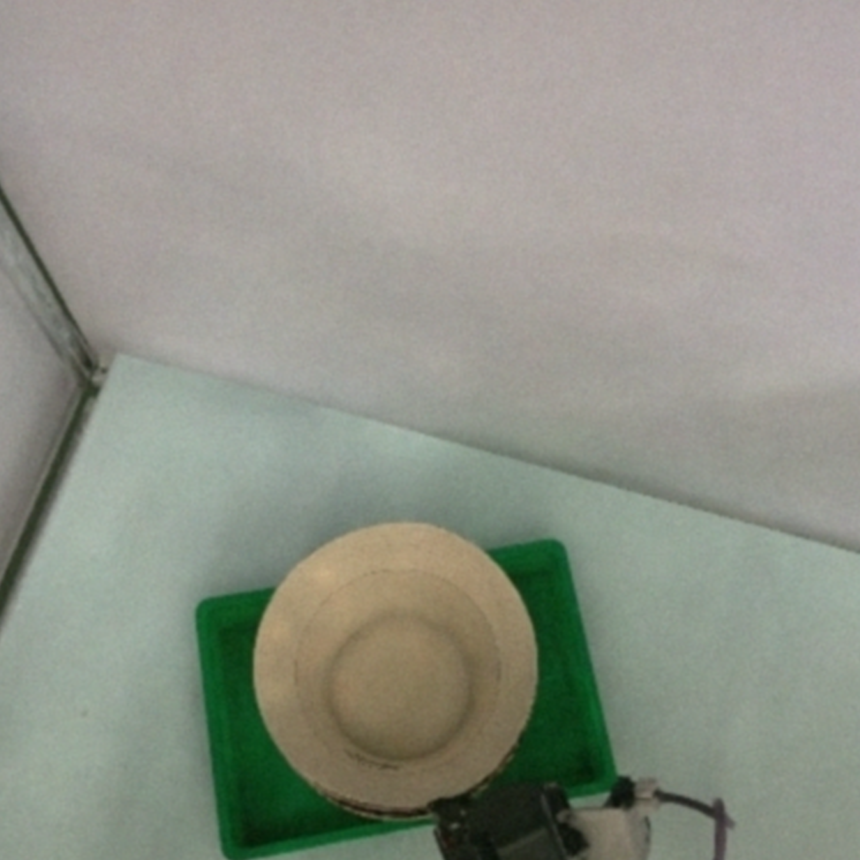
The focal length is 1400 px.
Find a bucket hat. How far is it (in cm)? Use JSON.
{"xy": [402, 637], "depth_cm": 134.3}
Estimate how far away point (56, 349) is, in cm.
148.4
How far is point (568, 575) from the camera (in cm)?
140.1
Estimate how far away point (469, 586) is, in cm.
127.4
